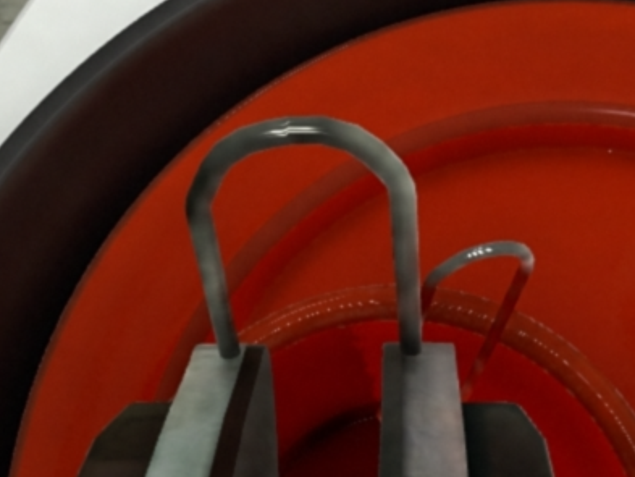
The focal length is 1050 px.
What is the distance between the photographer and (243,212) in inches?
10.24

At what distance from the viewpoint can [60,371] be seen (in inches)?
9.72

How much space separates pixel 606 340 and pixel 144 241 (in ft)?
0.38

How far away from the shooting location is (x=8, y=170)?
244 mm

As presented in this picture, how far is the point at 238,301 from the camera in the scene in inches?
10.29

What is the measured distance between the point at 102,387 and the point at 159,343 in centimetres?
1.6

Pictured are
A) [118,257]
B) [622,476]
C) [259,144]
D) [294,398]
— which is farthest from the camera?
[118,257]

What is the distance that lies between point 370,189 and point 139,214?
5.8 cm

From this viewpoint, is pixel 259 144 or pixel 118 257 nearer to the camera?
pixel 259 144

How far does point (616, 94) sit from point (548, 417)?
0.10 meters

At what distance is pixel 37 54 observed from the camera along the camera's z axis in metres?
0.32

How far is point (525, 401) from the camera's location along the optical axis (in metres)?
0.20

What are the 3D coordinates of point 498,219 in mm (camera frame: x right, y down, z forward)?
(47, -5, 266)

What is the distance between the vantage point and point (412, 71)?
0.26 meters

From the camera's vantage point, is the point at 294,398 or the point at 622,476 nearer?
the point at 622,476

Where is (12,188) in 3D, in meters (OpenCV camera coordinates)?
(-0.070, -0.012, 0.246)

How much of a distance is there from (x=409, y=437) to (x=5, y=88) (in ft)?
0.87

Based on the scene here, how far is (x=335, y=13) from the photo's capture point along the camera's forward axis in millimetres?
269

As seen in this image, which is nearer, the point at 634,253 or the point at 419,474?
the point at 419,474

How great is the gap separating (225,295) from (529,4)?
0.20 meters

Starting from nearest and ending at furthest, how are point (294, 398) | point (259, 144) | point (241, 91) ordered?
point (259, 144)
point (294, 398)
point (241, 91)

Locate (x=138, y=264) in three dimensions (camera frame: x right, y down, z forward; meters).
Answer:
(-0.043, 0.006, 0.254)

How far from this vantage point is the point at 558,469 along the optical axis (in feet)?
0.73
